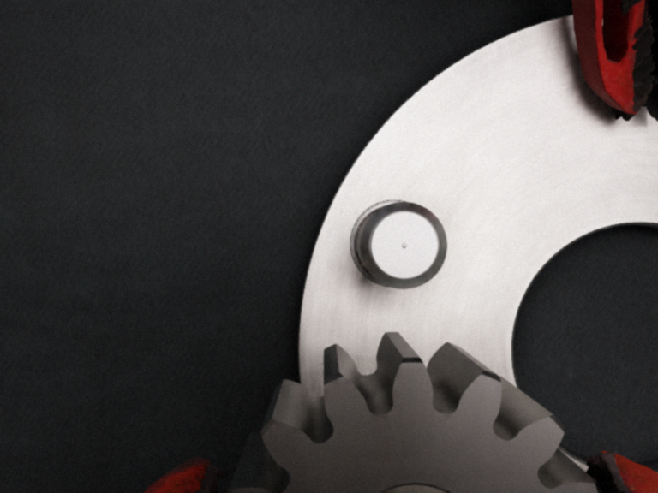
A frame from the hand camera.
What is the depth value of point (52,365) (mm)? 164 mm.
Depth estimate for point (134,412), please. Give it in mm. 164 mm.
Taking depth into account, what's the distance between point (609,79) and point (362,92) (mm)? 49 mm.
